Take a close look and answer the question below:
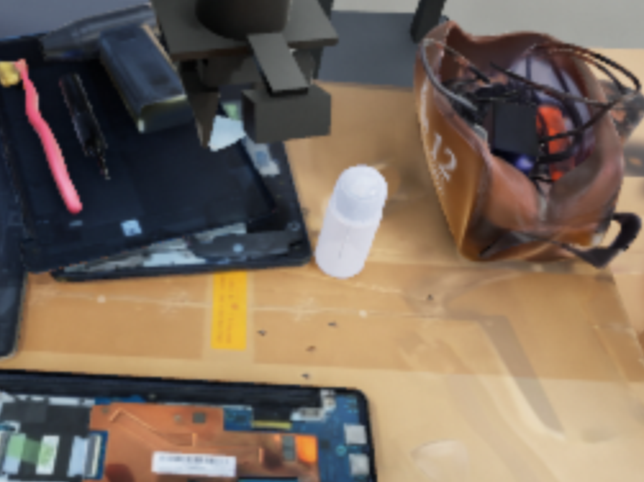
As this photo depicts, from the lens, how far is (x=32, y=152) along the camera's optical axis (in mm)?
580

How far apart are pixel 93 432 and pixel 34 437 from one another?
1.45 inches

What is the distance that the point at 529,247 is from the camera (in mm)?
582

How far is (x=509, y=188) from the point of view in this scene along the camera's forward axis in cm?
53.9

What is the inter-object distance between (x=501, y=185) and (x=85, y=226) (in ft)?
1.03

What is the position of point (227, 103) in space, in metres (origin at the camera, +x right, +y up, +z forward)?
(-0.092, 0.130, 0.670)

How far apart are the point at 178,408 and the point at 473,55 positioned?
17.99 inches

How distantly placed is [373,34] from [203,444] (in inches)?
42.17

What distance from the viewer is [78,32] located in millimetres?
633

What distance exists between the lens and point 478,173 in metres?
0.54

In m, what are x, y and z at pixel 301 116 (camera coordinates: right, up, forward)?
(-0.012, 0.065, 0.374)

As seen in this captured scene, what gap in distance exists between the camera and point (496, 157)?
1.821 feet

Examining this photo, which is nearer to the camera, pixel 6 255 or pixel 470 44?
pixel 6 255

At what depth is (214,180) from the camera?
1.955 ft

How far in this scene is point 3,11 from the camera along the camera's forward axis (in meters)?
0.78
